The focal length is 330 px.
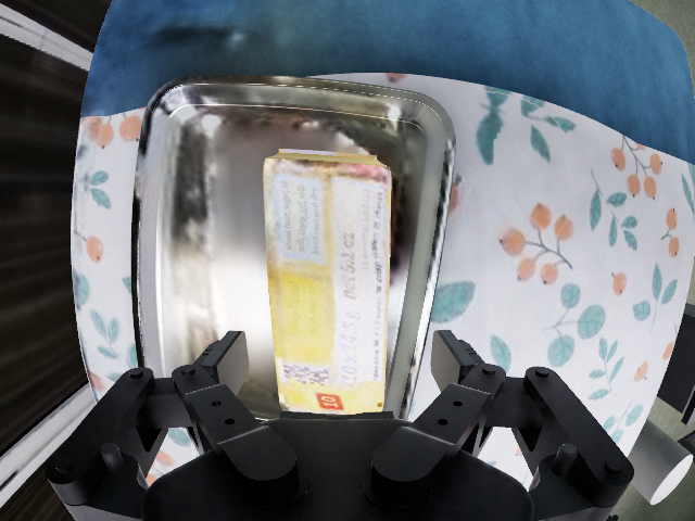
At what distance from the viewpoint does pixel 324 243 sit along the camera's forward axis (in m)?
0.186

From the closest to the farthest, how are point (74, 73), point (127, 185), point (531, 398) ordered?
point (531, 398) < point (127, 185) < point (74, 73)

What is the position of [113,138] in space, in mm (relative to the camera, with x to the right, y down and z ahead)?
(-177, -93, 195)

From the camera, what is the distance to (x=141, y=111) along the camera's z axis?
19.3 cm

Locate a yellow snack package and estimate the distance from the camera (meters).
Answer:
[340, 357], 0.199 meters

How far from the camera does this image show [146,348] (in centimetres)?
20.9

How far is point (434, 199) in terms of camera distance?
0.197m

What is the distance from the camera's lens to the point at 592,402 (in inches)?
9.66

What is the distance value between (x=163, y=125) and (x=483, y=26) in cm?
24.3

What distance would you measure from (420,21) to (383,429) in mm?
246

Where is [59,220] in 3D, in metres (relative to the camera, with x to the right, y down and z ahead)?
(-0.433, -0.060, 0.361)

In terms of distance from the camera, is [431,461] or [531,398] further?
[531,398]

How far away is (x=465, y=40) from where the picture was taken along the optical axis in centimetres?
19.2

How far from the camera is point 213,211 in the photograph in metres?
0.204

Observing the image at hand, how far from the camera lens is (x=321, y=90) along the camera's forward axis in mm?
182

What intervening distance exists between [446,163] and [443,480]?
17.5 cm

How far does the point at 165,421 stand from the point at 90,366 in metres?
0.221

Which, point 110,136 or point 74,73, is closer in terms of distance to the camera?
point 110,136
